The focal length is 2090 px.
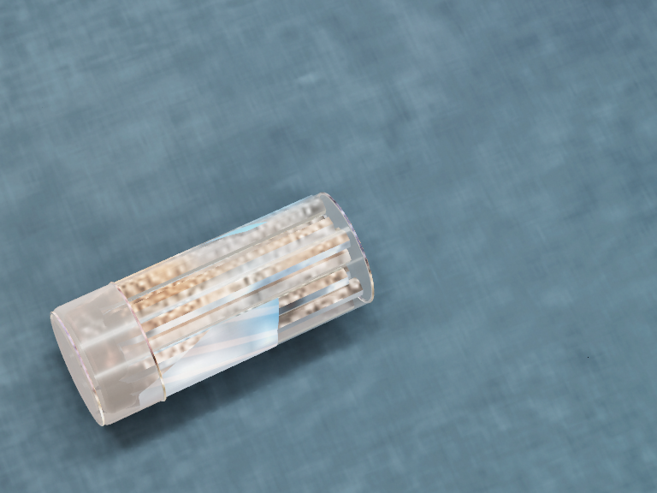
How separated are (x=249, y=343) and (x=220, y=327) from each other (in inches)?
0.60

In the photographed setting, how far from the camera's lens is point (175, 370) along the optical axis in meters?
0.780

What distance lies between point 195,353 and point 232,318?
19mm

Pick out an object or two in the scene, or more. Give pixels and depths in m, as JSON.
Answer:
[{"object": "clear jar", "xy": [235, 317], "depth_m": 0.782}]

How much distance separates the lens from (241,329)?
2.572 ft

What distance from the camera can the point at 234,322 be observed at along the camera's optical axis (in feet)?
2.566

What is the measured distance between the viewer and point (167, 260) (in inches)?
31.55

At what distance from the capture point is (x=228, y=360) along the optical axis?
2.595 ft

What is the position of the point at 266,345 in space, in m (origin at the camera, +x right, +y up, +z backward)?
(-0.024, -0.038, -0.796)

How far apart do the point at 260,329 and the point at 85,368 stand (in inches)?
2.69

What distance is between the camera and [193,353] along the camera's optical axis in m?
0.780

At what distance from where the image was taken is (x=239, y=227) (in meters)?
0.810

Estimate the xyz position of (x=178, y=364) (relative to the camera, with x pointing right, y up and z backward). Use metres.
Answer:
(-0.056, -0.044, -0.779)

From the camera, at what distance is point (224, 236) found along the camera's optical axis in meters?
0.801
